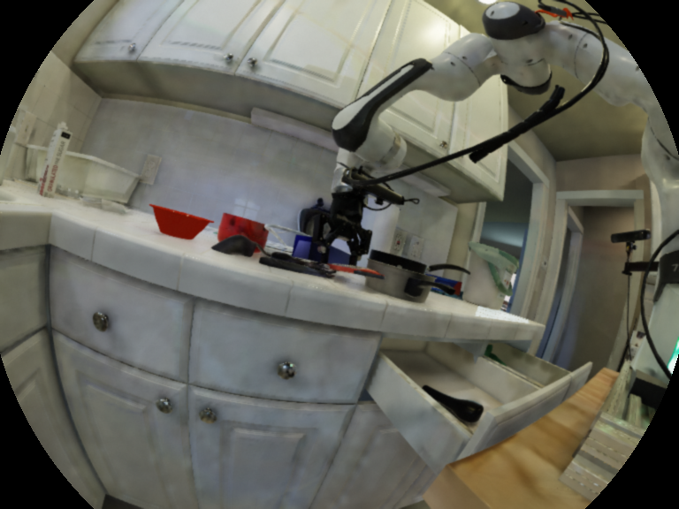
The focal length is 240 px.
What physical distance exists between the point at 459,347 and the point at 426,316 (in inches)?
11.77

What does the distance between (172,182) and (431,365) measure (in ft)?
3.602

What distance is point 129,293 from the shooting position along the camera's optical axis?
0.258m

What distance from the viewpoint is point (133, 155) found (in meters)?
0.689

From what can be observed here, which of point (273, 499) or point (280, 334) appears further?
point (273, 499)

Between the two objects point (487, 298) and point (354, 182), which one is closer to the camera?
point (354, 182)

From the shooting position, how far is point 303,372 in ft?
1.170

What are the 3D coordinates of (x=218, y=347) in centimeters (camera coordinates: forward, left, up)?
(31.0, 17.7, -13.7)

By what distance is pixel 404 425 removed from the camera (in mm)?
299

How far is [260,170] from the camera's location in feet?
2.874

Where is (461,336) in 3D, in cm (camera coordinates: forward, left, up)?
(44.9, -25.8, -17.2)

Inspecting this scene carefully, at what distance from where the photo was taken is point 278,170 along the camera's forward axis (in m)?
0.899

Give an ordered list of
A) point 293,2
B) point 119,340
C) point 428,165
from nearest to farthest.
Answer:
point 428,165
point 119,340
point 293,2

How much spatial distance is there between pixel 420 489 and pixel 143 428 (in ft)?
2.901

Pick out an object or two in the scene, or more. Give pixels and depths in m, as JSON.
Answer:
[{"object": "cabinet door", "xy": [299, 447], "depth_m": 0.371}, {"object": "red bowl", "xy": [185, 224], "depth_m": 0.389}]

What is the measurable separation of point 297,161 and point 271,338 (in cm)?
76.9

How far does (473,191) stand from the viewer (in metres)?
0.953

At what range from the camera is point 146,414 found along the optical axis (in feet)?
0.893
